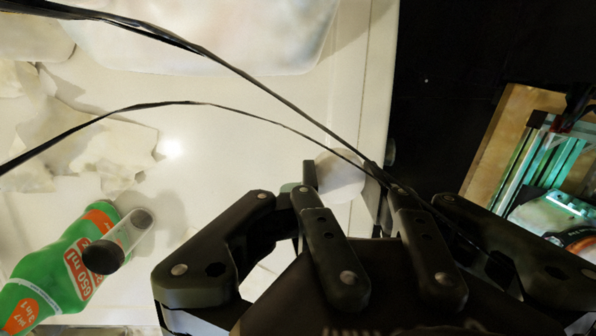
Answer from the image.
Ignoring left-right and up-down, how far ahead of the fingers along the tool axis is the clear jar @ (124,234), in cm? 17.1 centimeters.
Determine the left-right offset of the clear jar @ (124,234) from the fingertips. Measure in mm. Left by 266 millimeters.
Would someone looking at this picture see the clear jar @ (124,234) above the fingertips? No.
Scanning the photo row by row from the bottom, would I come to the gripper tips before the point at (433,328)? No.
